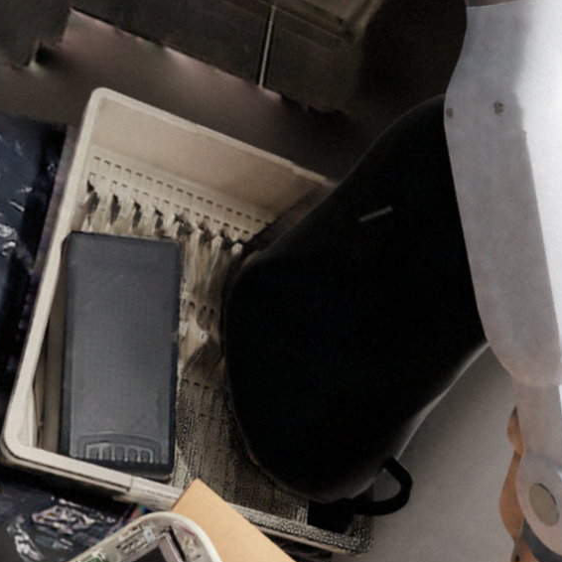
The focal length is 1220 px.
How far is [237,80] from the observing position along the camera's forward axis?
7.348 feet

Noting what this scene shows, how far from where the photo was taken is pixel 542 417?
0.59 metres

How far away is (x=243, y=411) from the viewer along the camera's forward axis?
48.12 inches

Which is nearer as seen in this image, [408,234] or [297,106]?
[408,234]

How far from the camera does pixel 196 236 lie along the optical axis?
1376 mm

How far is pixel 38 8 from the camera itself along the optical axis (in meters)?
2.12

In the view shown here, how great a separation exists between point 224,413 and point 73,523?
216mm

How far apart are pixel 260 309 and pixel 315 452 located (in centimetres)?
17.4

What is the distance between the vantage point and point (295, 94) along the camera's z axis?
228.7 cm

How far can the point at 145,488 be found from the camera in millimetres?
1167

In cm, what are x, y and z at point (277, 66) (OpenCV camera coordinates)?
(-0.7, -40.8, 230.3)

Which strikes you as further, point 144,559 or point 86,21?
point 86,21

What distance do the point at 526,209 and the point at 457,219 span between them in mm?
588

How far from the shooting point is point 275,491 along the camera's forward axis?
4.311 feet

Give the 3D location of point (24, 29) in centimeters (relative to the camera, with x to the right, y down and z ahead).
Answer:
(-44.1, -43.3, 207.9)

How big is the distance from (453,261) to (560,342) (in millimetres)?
559

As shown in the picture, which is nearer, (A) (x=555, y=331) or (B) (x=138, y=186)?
(A) (x=555, y=331)
